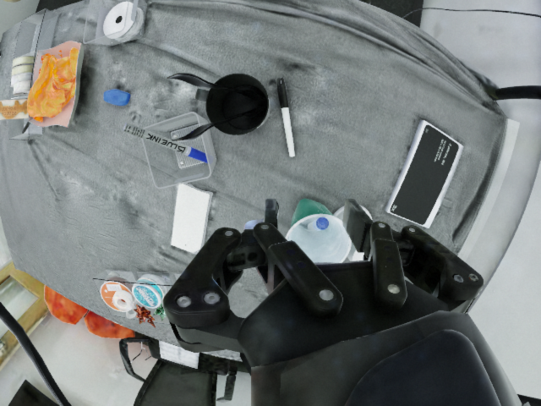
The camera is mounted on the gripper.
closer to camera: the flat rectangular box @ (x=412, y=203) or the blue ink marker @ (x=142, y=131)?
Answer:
It's the blue ink marker.
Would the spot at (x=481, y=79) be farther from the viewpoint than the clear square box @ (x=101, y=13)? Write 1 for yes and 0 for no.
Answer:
1
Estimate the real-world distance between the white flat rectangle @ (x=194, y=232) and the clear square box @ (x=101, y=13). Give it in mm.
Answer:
~494 millimetres
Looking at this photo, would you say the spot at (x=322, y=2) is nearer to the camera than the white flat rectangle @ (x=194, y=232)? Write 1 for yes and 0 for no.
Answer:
1
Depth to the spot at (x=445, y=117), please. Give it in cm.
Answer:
Maybe 36.6 centimetres.
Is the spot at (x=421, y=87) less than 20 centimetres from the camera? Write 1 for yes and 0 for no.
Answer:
0
